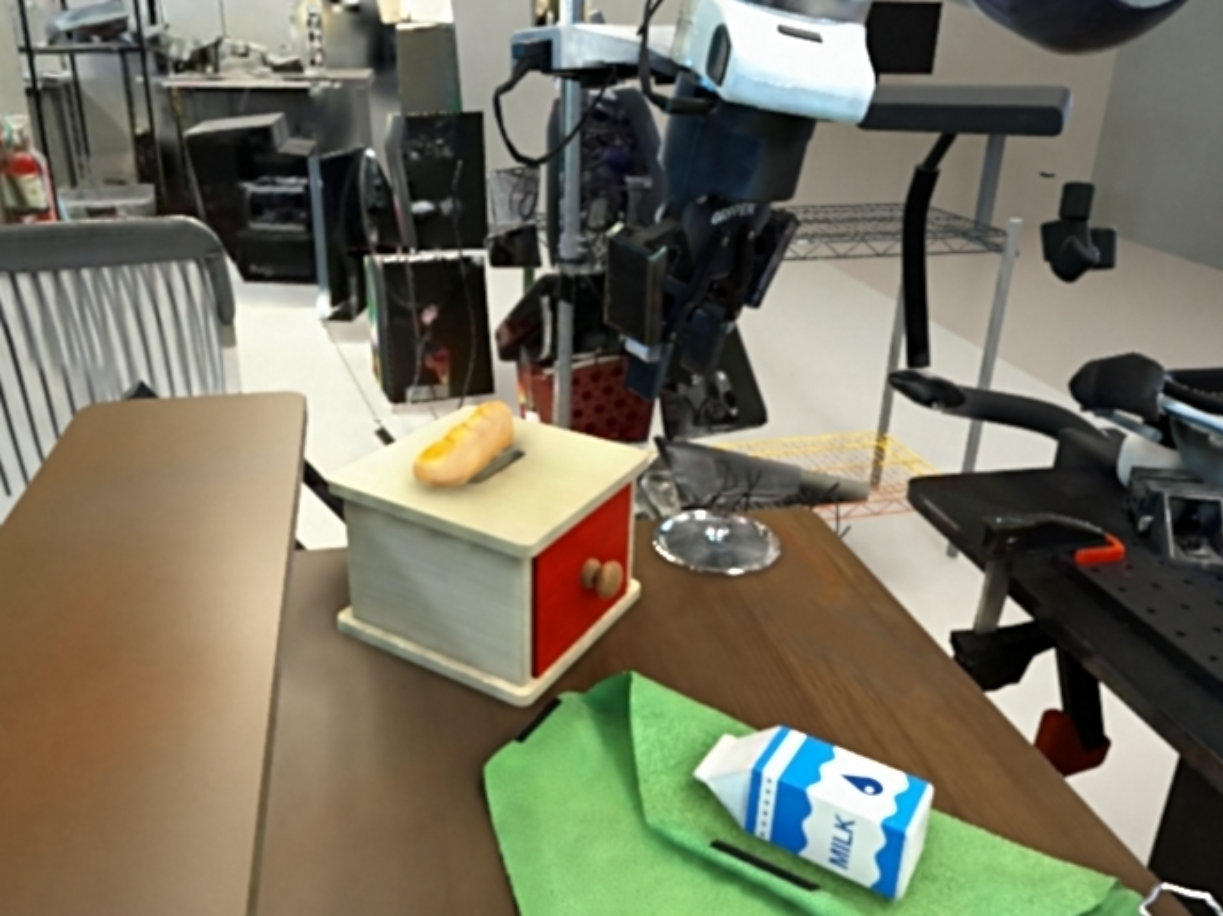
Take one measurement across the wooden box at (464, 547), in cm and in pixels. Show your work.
Actual span ~ 20.8 cm
Endpoints: (344, 516), (639, 593)
Span in pixels = sqrt((639 - 344)**2 + (593 - 516)**2) = 305 px
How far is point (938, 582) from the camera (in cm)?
208.7
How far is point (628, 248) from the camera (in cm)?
49.2
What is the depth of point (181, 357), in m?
0.963
